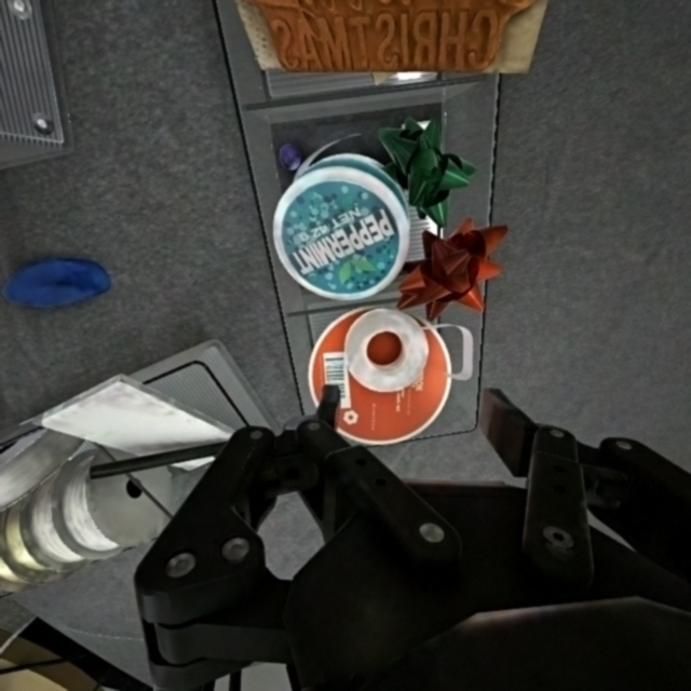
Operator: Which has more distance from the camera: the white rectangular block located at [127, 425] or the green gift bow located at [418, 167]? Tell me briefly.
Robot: I think the white rectangular block.
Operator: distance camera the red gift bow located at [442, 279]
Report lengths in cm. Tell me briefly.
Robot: Its depth is about 19 centimetres.
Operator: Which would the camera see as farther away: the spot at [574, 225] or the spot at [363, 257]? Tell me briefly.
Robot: The farther one is the spot at [574, 225].
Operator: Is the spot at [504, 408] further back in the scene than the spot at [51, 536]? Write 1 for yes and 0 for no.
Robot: 0
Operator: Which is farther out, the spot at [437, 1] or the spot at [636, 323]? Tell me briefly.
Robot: My answer is the spot at [636, 323].
